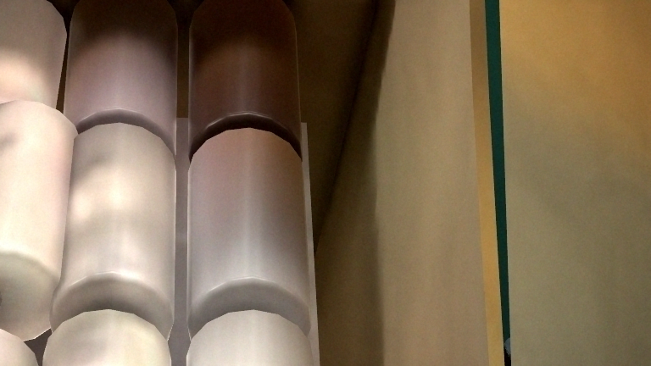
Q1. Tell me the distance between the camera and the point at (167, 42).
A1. 41.3 in

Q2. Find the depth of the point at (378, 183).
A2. 39.8 in

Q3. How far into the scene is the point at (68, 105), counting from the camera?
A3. 39.9 in

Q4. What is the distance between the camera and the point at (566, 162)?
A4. 31.0 in

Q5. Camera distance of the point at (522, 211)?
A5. 29.5 in

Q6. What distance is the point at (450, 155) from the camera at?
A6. 32.0 in

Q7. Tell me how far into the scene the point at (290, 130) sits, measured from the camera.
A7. 39.5 in

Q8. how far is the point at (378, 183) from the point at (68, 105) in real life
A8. 4.9 in

